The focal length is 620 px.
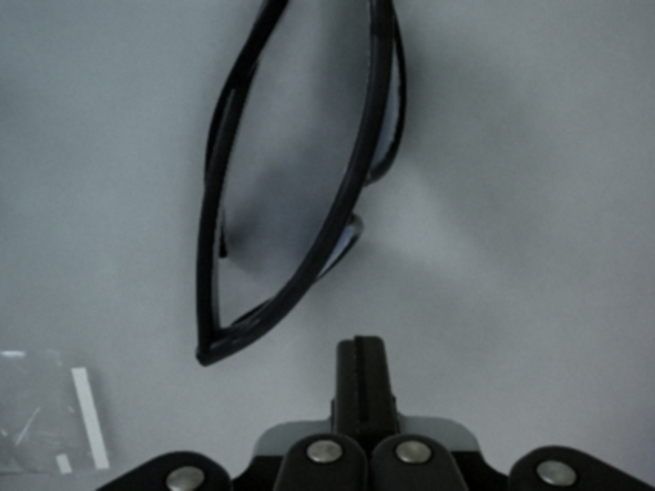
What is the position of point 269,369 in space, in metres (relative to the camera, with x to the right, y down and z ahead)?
(-0.022, 0.047, 0.235)

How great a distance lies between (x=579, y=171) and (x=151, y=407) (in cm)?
18.1

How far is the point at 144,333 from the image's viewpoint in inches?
9.11

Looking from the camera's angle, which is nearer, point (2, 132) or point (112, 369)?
point (2, 132)

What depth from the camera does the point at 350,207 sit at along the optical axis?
0.17 metres

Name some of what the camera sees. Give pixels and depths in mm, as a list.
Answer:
- black sunglasses [388,120]: 183 mm
- clear bag [9,434]: 228 mm

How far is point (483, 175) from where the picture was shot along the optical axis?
0.692 ft

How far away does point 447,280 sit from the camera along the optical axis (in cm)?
22.2

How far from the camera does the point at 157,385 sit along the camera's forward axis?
9.36 inches

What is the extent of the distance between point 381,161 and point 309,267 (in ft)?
0.13

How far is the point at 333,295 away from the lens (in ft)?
0.74

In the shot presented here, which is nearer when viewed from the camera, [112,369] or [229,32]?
[229,32]

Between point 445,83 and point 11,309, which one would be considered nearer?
point 445,83

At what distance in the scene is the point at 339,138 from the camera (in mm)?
208

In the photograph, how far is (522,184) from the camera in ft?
0.69

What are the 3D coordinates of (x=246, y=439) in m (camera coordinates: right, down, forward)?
(-0.032, 0.077, 0.244)

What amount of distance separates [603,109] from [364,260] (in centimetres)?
9.5

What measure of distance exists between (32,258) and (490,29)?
177mm
